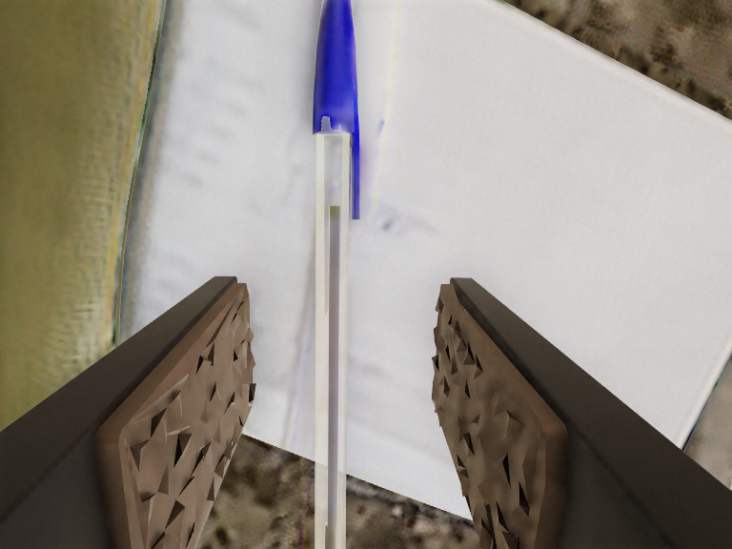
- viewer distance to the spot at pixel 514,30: 108 mm
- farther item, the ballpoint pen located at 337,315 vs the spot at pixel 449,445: the ballpoint pen located at 337,315
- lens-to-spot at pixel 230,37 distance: 104 mm
